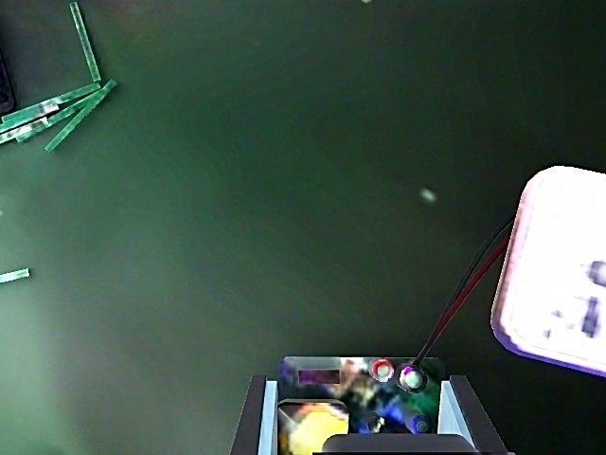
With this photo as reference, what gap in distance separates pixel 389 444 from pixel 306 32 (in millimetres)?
184

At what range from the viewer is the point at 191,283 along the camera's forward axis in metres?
0.220

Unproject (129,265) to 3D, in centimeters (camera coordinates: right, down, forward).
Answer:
(-6.5, 1.4, 22.1)

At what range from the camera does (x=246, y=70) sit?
0.234 meters

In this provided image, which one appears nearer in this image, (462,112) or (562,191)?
(562,191)

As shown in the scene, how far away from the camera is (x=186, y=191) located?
226 mm

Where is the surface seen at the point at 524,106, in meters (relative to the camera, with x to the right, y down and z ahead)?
(0.086, -0.047, 0.230)

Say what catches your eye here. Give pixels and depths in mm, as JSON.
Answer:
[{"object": "green strips", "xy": [37, 111], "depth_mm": 227}, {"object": "green offcut", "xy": [25, 271], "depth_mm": 219}]

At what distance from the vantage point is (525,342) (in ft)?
0.406

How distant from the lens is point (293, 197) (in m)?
0.225

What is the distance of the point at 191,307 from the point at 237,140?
0.065 m

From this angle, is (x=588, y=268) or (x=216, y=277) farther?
(x=216, y=277)

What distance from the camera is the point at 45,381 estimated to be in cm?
21.4

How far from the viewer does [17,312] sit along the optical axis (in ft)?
0.718

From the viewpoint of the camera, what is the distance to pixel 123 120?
23.1 centimetres

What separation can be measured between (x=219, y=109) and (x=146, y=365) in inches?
3.93

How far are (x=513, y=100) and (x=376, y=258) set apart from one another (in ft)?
0.270
